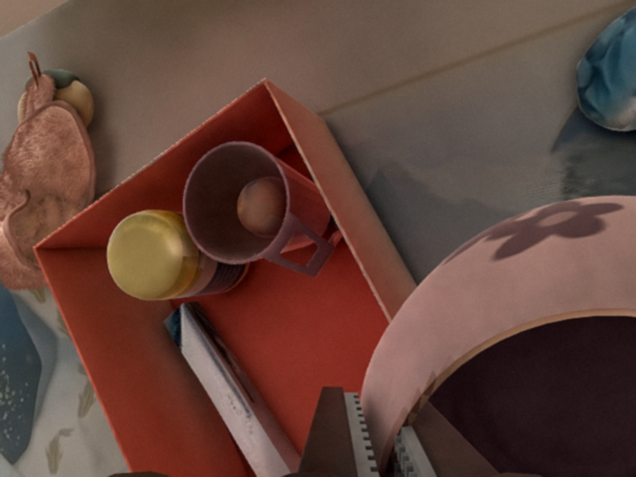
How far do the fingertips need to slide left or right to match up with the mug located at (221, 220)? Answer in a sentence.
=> Measured sideways from the fingers, the position of the mug located at (221, 220) is 3.1 inches left.
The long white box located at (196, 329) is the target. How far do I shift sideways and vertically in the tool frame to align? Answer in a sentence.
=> To line the gripper up with the long white box located at (196, 329) in its own frame, it should move 4.3 inches left and 1.1 inches down.
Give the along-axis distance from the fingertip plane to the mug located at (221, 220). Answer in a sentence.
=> Depth-wise, along the approach, the mug located at (221, 220) lies in front of the fingers by 10.4 inches.
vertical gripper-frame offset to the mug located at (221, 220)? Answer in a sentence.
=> The up/down move of the end effector in its own frame that lines it up with the mug located at (221, 220) is 2.3 inches up.
